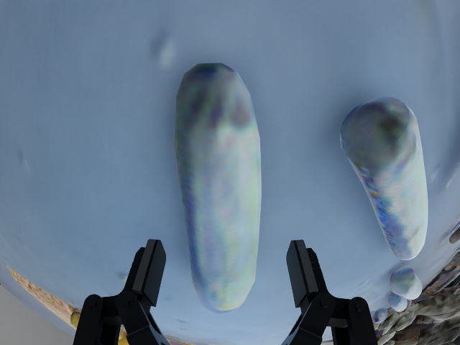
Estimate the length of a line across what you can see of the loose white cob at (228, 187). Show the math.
Actual size ≈ 3.9 cm
Edges: (180, 189), (261, 186)
Size in pixels = sqrt((261 - 180)^2 + (189 - 186)^2) = 81 px
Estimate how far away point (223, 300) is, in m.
0.13
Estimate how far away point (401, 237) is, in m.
0.11
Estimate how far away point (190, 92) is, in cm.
7.2
